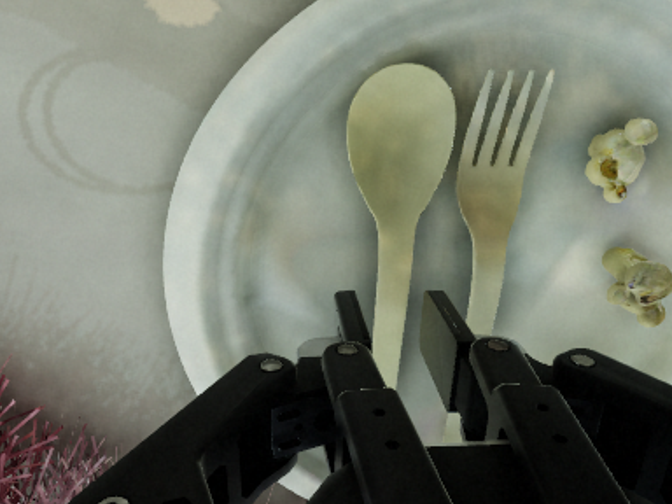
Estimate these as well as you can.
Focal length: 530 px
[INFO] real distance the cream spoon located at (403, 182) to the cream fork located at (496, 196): 0.034 metres
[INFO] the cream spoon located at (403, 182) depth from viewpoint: 0.184 metres
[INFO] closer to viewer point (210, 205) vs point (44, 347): point (210, 205)
